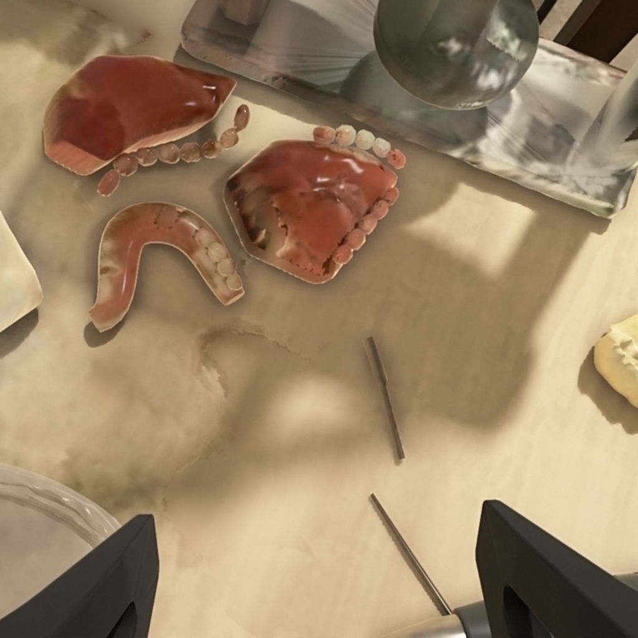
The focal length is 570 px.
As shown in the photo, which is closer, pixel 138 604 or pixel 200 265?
pixel 138 604

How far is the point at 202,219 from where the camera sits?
0.678ft

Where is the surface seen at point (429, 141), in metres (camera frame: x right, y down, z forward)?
(0.044, -0.070, 0.227)

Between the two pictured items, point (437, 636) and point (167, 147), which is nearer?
point (437, 636)

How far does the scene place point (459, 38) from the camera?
0.619ft

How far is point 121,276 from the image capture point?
0.197 m

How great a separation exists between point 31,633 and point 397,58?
7.30 inches

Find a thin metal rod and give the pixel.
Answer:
(427,581)

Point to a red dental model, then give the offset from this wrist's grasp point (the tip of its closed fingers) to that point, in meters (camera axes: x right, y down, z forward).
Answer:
[93,133], offset (-0.076, -0.103, 0.087)

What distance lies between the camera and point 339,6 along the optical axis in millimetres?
230

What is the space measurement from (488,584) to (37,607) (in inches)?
2.87

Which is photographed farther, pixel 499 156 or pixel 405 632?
pixel 499 156

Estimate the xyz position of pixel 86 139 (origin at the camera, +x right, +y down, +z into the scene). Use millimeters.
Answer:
(-79, -61, 196)

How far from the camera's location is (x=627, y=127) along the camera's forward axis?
20.3 centimetres

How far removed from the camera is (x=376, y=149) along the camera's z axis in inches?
8.18

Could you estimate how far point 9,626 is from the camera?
6.7 cm

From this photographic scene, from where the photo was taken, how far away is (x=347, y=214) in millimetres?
204

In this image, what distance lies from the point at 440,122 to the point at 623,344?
0.107 m
